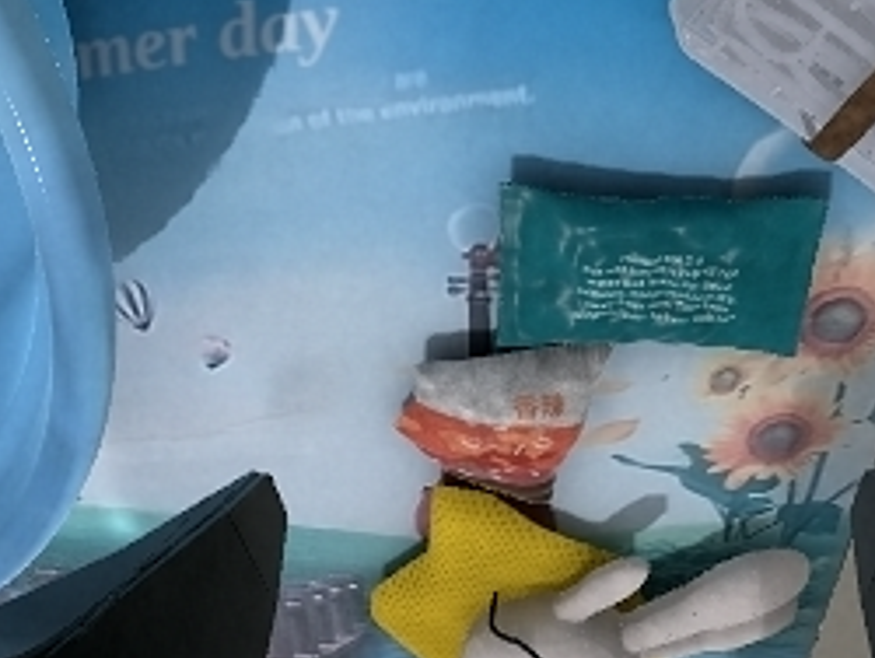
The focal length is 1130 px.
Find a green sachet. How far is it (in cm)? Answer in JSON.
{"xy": [656, 264], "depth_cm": 28.1}
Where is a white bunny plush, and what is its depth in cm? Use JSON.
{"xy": [502, 610], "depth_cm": 37.7}
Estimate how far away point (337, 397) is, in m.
0.34
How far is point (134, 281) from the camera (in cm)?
30.4
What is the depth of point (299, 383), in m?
0.33
